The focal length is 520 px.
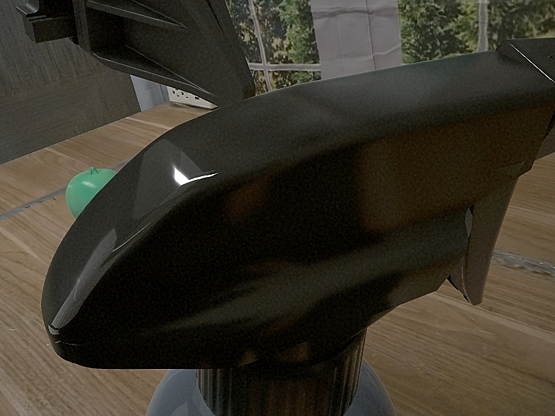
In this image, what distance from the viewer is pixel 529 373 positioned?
1.152ft

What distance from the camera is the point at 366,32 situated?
76.7 centimetres

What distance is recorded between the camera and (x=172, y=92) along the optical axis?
1.058 meters

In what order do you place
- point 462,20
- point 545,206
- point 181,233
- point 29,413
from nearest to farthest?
point 181,233 < point 29,413 < point 545,206 < point 462,20

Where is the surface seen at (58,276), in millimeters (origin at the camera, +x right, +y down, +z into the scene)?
(-28, 9, 67)

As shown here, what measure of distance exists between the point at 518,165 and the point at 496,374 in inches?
12.50

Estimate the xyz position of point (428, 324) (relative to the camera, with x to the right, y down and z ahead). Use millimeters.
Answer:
(118, 91, 406)

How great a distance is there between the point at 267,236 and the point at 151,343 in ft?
0.067

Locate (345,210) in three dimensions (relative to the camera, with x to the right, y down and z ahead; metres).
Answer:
(0.009, 0.000, 0.071)

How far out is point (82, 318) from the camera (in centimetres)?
6.3

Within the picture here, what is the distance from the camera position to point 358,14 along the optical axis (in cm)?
76.0

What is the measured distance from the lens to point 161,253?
62mm

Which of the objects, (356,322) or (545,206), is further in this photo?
(545,206)

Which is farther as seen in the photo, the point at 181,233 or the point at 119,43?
the point at 119,43

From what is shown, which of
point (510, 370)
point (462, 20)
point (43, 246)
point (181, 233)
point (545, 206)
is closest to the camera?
point (181, 233)

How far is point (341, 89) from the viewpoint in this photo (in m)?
0.072

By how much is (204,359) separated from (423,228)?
3.8cm

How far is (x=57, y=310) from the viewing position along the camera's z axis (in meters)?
0.065

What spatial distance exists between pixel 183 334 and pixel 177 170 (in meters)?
0.021

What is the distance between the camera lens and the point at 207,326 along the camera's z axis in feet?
0.222

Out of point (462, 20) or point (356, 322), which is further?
point (462, 20)

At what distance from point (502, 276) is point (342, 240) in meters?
0.416

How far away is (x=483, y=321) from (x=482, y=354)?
3.6 cm
